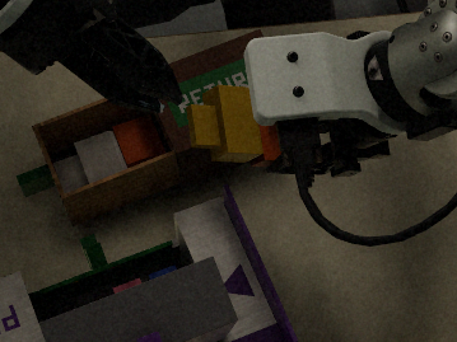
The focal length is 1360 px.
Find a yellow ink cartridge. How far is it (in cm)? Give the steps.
Position in the image: (228, 121)
Opposite edges: (218, 85), (229, 161)
Size in the image = √((229 - 218)² + (161 - 85)²) = 77 px
True size ≈ 4.7 cm
Depth = focal length × true size / size in the image = 1360 × 4.7 / 77 = 83.0 cm
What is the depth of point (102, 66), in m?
0.805
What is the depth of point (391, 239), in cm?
72.5
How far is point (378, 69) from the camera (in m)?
0.763
